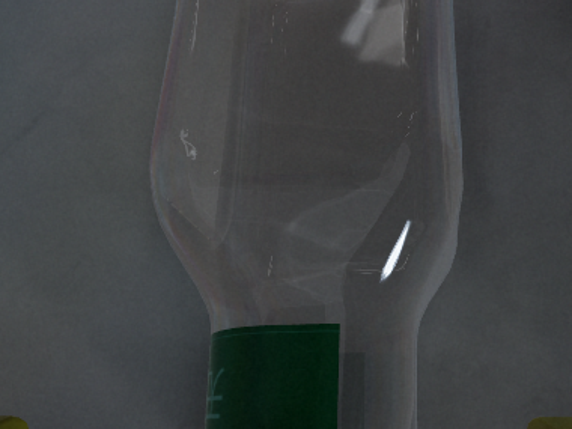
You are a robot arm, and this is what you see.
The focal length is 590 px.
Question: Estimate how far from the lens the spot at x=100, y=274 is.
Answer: ~16.3 centimetres

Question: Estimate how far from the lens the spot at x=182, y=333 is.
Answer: ~15.1 centimetres

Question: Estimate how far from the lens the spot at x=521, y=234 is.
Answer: ~14.0 centimetres

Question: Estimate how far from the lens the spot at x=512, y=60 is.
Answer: ~16.1 centimetres

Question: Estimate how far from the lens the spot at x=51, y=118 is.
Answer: ~19.0 centimetres

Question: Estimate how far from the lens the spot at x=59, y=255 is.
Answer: ~16.9 centimetres

